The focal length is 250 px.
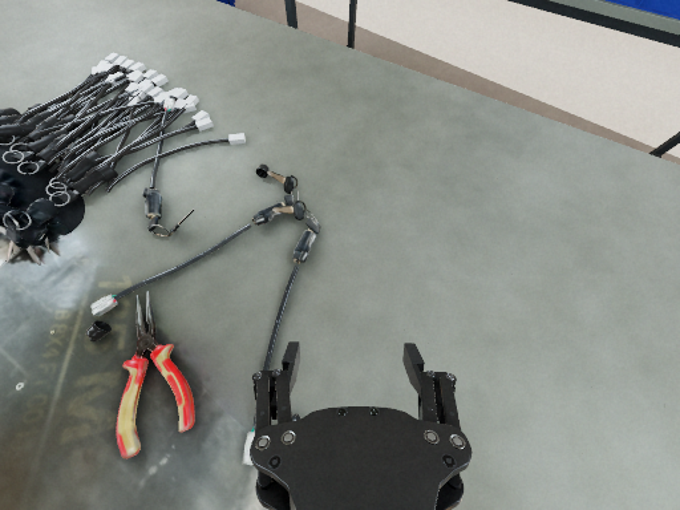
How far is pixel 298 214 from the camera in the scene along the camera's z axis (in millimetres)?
379

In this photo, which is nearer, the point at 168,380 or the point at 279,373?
the point at 279,373

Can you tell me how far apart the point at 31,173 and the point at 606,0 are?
1.463 m

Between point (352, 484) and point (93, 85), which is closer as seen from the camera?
point (352, 484)

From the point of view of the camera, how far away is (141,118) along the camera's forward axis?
454 millimetres

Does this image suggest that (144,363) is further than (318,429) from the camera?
Yes

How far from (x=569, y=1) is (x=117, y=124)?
1287 millimetres

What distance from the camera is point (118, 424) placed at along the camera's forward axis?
0.834 ft

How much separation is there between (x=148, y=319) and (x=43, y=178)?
1.048 feet

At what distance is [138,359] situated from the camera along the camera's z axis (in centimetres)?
28.2

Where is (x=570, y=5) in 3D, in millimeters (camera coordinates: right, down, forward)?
(723, -781, 796)

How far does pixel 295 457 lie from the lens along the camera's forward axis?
9.9 cm

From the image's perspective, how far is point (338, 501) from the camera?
8.6 cm

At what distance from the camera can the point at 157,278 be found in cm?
33.1

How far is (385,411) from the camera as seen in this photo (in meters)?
0.118

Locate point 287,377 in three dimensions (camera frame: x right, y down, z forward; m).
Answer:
(-0.029, 0.069, 0.142)

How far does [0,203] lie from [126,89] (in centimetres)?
30.7
